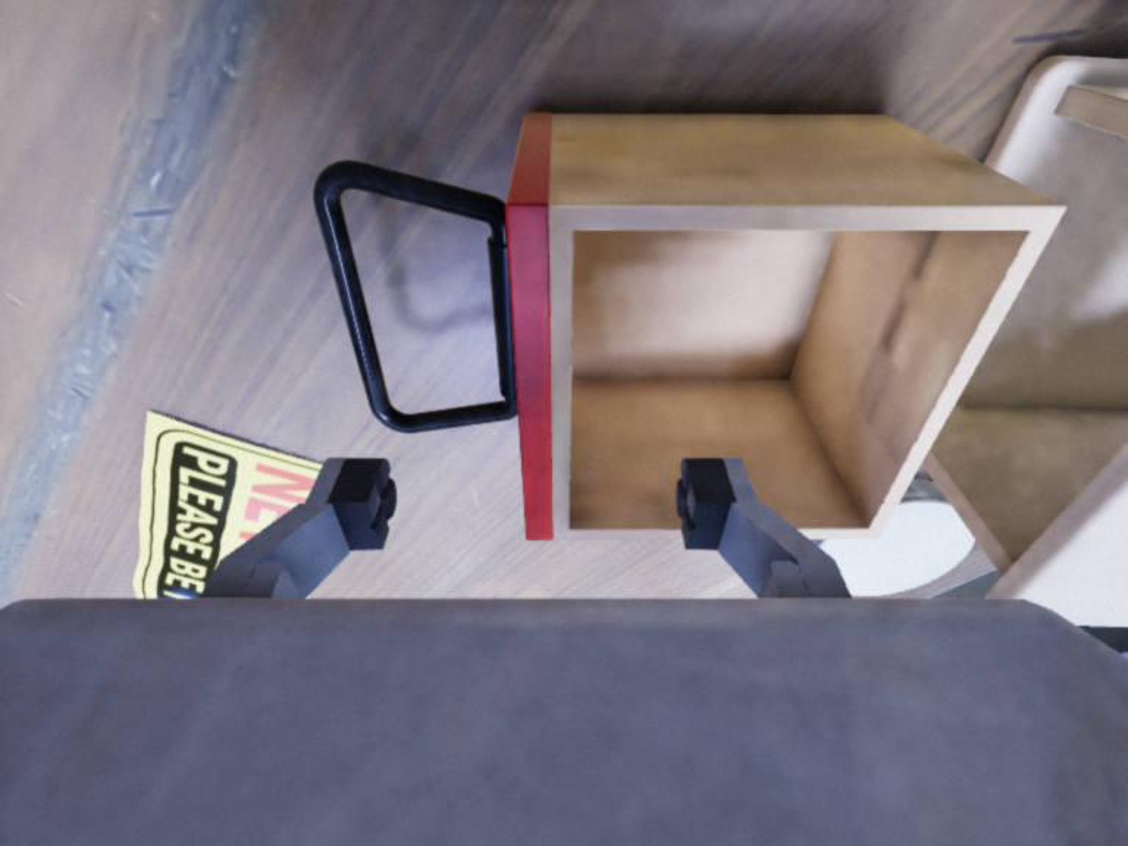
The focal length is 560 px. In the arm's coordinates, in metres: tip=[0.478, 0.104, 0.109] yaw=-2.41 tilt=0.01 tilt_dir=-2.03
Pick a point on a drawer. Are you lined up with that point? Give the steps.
Drawer: pixel (830, 379)
Where the gripper would land: (537, 432)
Offset right in the image: about 0.110 m
Offset up in the image: about -0.021 m, after correcting for the viewing angle (in raw pixels, the point is above the landing spot)
Image right, in the arm's axes = (cos(yaw), sin(yaw)) = (cos(-2.41), sin(-2.41)) = (-0.744, -0.668)
Image up, in the arm's axes = (-sin(yaw), cos(yaw)) = (0.668, -0.744)
Move = offset right * image right + offset up * image up = 0.110 * (-0.744, -0.668) + (-0.021) * (0.668, -0.744) = (-0.096, -0.058) m
Target = tip + move = (0.478, 0.104) + (-0.096, -0.058) = (0.382, 0.046) m
Length of the move = sqrt((-0.096)^2 + (-0.058)^2) = 0.112 m
Lined up (within 0.02 m)? 0.112 >= 0.02, so no
